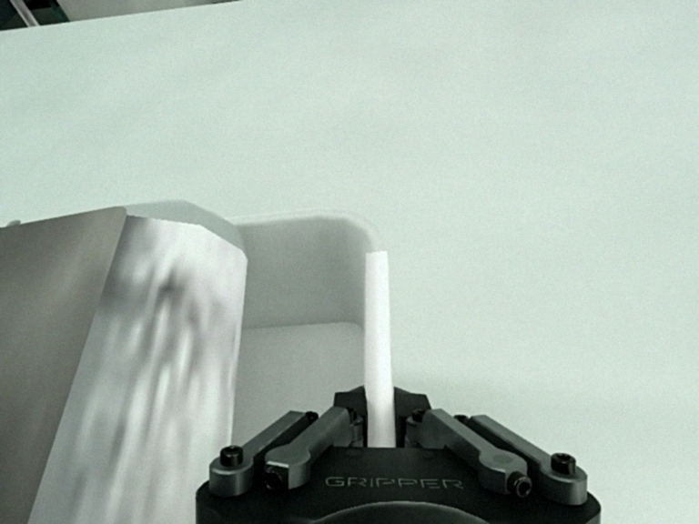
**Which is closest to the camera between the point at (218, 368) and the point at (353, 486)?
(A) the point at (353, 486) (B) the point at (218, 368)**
(A) the point at (353, 486)

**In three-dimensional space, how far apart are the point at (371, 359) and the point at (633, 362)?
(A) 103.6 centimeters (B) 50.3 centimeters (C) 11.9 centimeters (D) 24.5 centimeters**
(D) 24.5 centimeters

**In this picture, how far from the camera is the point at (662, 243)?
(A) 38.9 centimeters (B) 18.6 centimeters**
(A) 38.9 centimeters

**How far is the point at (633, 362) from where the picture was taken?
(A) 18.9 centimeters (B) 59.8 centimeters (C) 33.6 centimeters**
(C) 33.6 centimeters

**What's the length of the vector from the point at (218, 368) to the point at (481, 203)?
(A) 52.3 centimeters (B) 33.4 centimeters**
(B) 33.4 centimeters

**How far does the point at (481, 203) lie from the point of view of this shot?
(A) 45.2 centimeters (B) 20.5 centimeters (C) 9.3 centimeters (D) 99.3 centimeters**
(A) 45.2 centimeters

